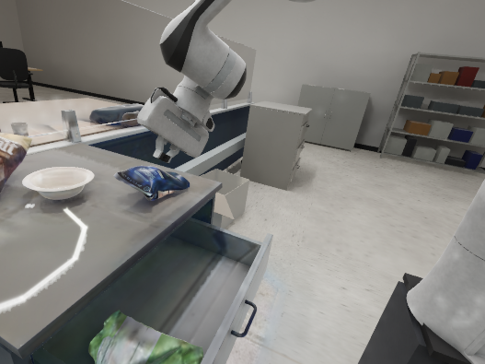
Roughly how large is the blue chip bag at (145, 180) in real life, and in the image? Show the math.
Physical size ~ 16.2 cm
Edge pixels: (118, 171), (177, 191)
Size in pixels = sqrt((177 - 118)**2 + (191 - 171)**2) = 62 px
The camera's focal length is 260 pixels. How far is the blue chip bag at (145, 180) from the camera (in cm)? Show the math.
Distance from the camera = focal length * physical size / size in pixels = 260 * 16.2 / 62 = 67.9 cm
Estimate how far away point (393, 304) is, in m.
0.503
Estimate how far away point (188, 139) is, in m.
0.629
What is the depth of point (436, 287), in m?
0.402
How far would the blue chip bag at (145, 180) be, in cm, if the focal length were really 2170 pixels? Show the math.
Distance from the camera = focal length * physical size / size in pixels = 2170 * 16.2 / 62 = 567.0 cm
